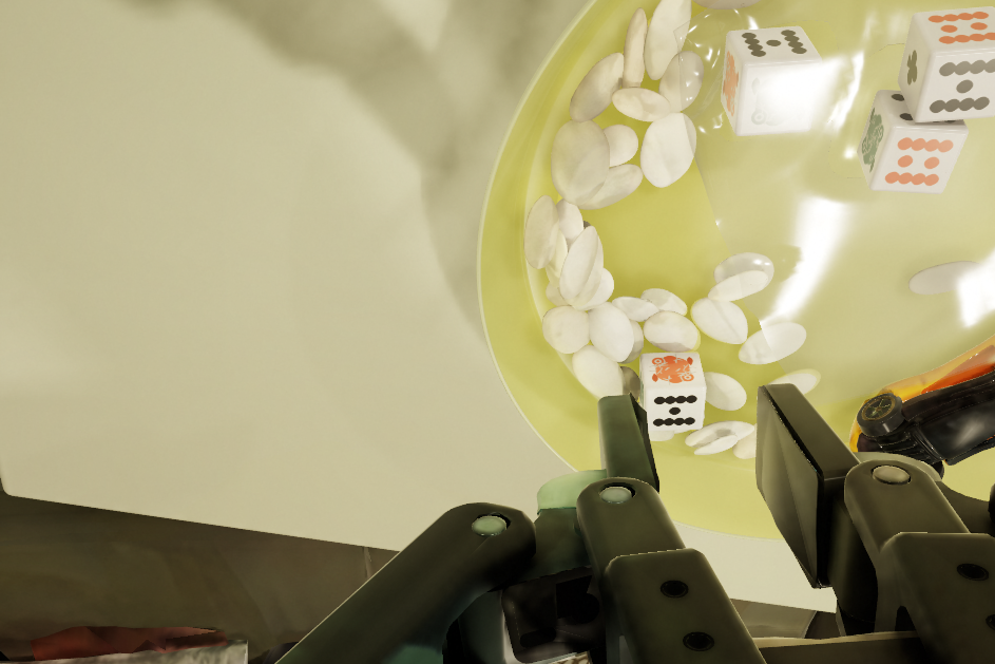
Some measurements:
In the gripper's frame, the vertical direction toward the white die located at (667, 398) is down.
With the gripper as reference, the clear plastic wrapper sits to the right.
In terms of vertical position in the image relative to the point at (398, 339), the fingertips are further down.
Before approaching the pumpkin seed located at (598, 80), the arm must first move 0.7 in left and 2.5 in up.
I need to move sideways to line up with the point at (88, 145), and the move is 5.2 in left.
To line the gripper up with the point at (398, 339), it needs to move 2.7 in left.
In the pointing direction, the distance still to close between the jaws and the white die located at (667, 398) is 2.1 in.
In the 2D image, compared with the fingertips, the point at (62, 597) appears lower.
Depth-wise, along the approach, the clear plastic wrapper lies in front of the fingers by 0.9 in.
